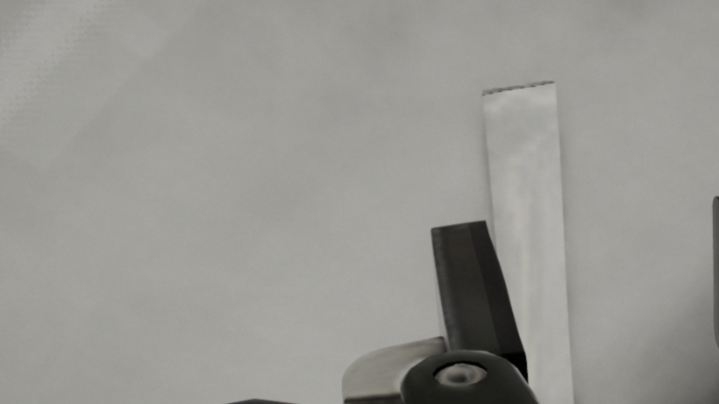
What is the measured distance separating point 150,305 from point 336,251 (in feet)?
0.121

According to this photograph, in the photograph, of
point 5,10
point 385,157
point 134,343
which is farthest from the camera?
point 134,343

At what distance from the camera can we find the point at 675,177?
0.779ft

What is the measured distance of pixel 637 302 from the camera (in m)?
0.256

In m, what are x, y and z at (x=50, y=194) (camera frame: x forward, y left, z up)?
(0.231, 0.054, 0.001)

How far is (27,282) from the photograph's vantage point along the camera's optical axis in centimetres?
24.2

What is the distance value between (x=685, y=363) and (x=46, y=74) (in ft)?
0.458

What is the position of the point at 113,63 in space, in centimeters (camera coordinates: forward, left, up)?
(21.6, 4.0, 2.3)

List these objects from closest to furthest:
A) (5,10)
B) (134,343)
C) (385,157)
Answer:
(5,10) < (385,157) < (134,343)

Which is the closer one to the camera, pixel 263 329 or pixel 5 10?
pixel 5 10

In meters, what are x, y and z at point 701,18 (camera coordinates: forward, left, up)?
(0.218, -0.058, 0.031)

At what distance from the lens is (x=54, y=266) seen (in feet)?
0.789

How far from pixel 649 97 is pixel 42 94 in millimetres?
103

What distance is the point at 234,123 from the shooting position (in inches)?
8.83

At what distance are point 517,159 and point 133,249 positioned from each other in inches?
2.82

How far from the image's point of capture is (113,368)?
25.7 cm

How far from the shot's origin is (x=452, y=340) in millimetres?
135

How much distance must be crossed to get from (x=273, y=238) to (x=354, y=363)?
0.103 metres

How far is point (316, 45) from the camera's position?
0.216 m

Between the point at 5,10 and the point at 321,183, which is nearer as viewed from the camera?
the point at 5,10

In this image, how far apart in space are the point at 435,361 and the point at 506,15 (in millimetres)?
102

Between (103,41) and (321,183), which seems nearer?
(103,41)

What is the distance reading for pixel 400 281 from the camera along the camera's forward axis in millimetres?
248
